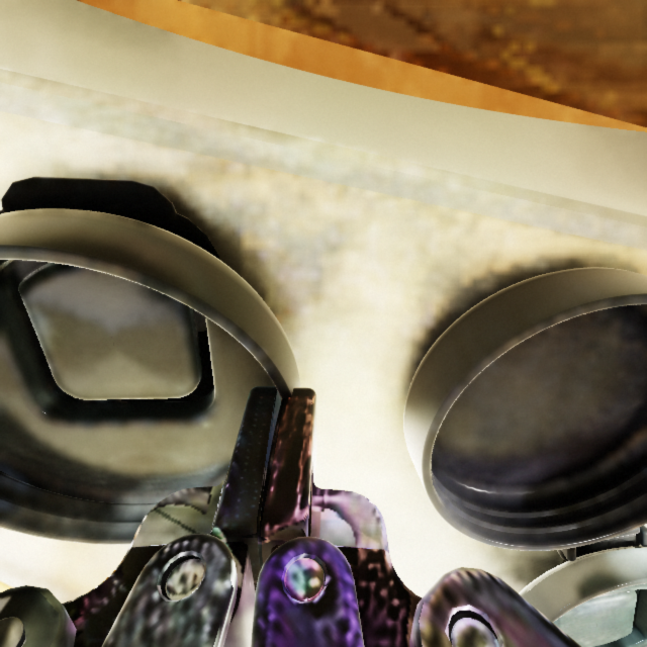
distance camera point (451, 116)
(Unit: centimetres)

1.7cm

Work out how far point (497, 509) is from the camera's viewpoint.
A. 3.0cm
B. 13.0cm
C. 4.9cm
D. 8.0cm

B

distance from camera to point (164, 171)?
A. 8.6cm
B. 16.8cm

A

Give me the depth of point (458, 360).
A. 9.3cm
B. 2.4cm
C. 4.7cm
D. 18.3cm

A

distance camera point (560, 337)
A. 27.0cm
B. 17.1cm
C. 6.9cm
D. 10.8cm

D

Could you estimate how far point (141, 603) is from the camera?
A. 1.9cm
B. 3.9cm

B

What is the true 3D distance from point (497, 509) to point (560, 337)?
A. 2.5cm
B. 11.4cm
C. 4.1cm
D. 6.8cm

D

